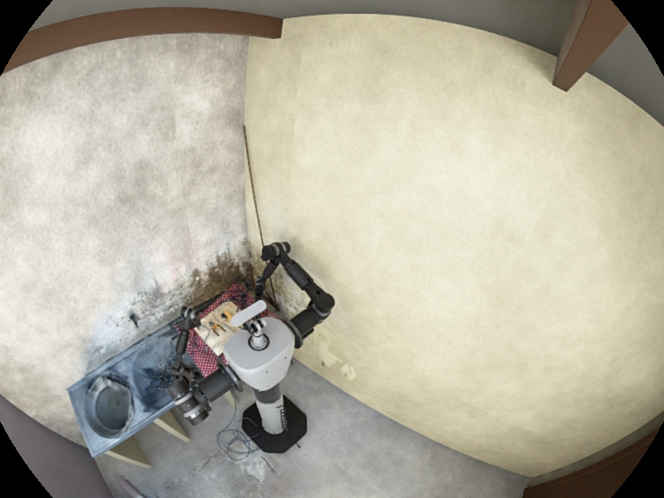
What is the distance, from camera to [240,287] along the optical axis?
76.36 inches

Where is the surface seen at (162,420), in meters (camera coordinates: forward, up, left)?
(1.164, -1.125, 1.114)

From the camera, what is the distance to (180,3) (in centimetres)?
51.9

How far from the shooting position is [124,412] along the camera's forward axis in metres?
1.00

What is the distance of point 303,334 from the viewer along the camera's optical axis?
1.17 metres

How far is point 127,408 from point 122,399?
76 mm

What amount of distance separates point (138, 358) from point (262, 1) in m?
2.10

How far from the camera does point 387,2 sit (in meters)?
0.56

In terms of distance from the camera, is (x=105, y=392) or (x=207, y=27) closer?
(x=207, y=27)

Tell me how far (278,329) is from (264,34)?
4.523 ft

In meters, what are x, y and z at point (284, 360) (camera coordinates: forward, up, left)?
(1.024, -0.481, 0.202)

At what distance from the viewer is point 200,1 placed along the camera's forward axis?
21.26 inches

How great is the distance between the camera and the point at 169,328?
4.968ft

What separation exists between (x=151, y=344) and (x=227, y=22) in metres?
1.95

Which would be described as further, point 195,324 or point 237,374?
point 195,324

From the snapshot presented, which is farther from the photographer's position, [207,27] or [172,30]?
[207,27]

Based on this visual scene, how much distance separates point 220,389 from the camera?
85.5 cm
